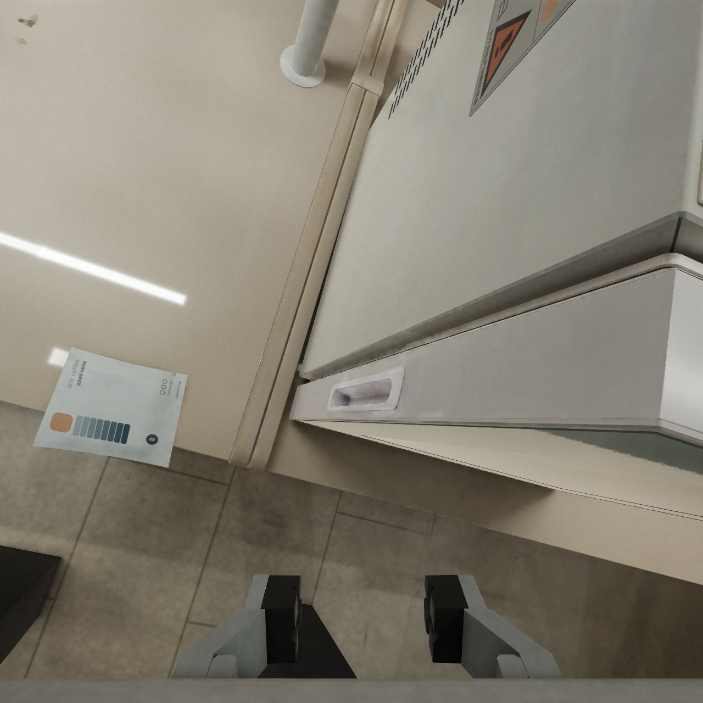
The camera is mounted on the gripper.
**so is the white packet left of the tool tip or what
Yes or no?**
yes

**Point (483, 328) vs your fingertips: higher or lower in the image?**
higher

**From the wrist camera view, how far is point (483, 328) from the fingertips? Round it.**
approx. 4 inches

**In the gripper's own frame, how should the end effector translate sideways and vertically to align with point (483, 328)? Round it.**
2 inches right; 3 inches up

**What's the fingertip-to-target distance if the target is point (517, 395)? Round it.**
approx. 3 inches

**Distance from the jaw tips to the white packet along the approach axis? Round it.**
approx. 13 inches

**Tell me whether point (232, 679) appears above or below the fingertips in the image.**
below

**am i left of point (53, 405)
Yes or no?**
no

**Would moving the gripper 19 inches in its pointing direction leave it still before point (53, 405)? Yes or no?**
no

